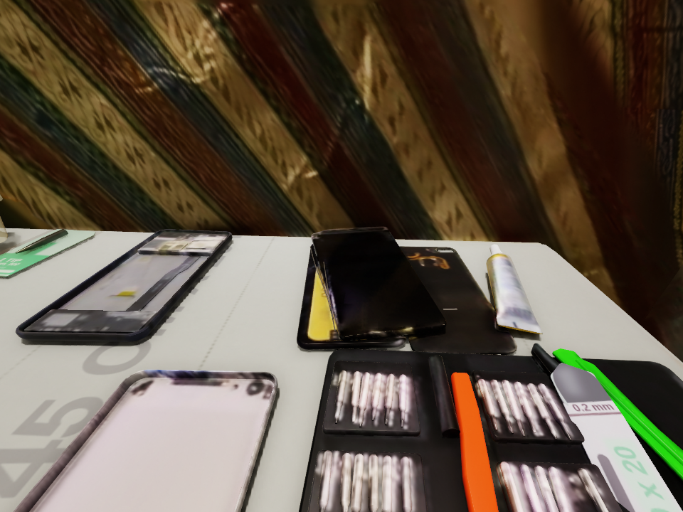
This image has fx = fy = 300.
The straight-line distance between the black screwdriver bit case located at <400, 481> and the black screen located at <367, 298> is 5 in.
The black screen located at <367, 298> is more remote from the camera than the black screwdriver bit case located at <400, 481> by 4 in.
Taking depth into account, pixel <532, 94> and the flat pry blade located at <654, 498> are 11 in apart.
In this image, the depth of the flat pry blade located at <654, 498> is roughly 4 in.
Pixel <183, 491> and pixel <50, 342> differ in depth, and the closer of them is pixel <183, 491>.
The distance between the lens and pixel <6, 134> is 12 in.
